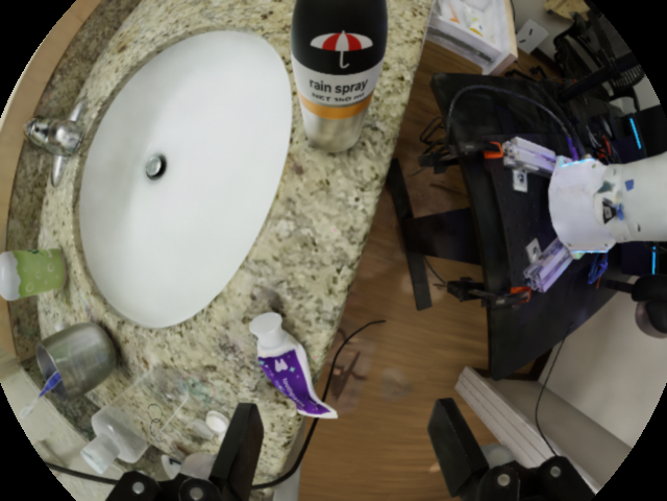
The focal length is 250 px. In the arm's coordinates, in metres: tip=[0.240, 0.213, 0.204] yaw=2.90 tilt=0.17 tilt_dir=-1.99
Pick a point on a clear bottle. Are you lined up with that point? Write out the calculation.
Clear bottle: pixel (129, 429)
Where the gripper would land: (334, 310)
Error right in the image ≈ -0.183 m
Error up in the image ≈ -0.093 m
Image right, in the arm's axes = (cos(yaw), sin(yaw)) = (cos(2.90), sin(2.90)) = (-0.971, 0.239)
Image up, in the arm's axes = (-sin(yaw), cos(yaw)) = (-0.239, -0.971)
Move = error right × image right + error up × image up = -0.183 × (-0.971, 0.239) + (-0.093) × (-0.239, -0.971) = (0.200, 0.047) m
Target = tip + move = (0.240, 0.213) + (0.200, 0.047) = (0.440, 0.260) m
Length of the move = √(0.200² + 0.047²) = 0.205 m
Lined up (within 0.02 m)? 0.205 ≥ 0.02, so no
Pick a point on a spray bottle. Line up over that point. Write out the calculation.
Spray bottle: pixel (321, 56)
Where the gripper would land: (334, 310)
Error right in the image ≈ -0.011 m
Error up in the image ≈ 0.155 m
Image right, in the arm's axes = (cos(yaw), sin(yaw)) = (cos(2.90), sin(2.90)) = (-0.971, 0.239)
Image up, in the arm's axes = (-sin(yaw), cos(yaw)) = (-0.239, -0.971)
Move = error right × image right + error up × image up = -0.011 × (-0.971, 0.239) + 0.155 × (-0.239, -0.971) = (-0.026, -0.153) m
Target = tip + move = (0.240, 0.213) + (-0.026, -0.153) = (0.214, 0.060) m
Length of the move = √((-0.026)² + (-0.153)²) = 0.155 m
Lined up before the move (within 0.02 m)? 0.155 ≥ 0.02, so no
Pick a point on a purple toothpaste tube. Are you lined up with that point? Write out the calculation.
Purple toothpaste tube: pixel (292, 374)
Where the gripper would land: (334, 310)
Error right in the image ≈ -0.043 m
Error up in the image ≈ -0.061 m
Image right, in the arm's axes = (cos(yaw), sin(yaw)) = (cos(2.90), sin(2.90)) = (-0.971, 0.239)
Image up, in the arm's axes = (-sin(yaw), cos(yaw)) = (-0.239, -0.971)
Move = error right × image right + error up × image up = -0.043 × (-0.971, 0.239) + (-0.061) × (-0.239, -0.971) = (0.056, 0.049) m
Target = tip + move = (0.240, 0.213) + (0.056, 0.049) = (0.296, 0.262) m
Length of the move = √(0.056² + 0.049²) = 0.074 m
Lined up (within 0.02 m)? 0.074 ≥ 0.02, so no
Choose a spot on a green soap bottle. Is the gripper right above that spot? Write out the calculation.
Green soap bottle: pixel (56, 272)
Where the gripper would land: (334, 310)
Error right in the image ≈ -0.411 m
Error up in the image ≈ 0.027 m
Image right, in the arm's axes = (cos(yaw), sin(yaw)) = (cos(2.90), sin(2.90)) = (-0.971, 0.239)
Image up, in the arm's axes = (-sin(yaw), cos(yaw)) = (-0.239, -0.971)
Move = error right × image right + error up × image up = -0.411 × (-0.971, 0.239) + 0.027 × (-0.239, -0.971) = (0.393, -0.124) m
Target = tip + move = (0.240, 0.213) + (0.393, -0.124) = (0.633, 0.089) m
Length of the move = √(0.393² + (-0.124)²) = 0.412 m
Lined up (within 0.02 m)? 0.412 ≥ 0.02, so no
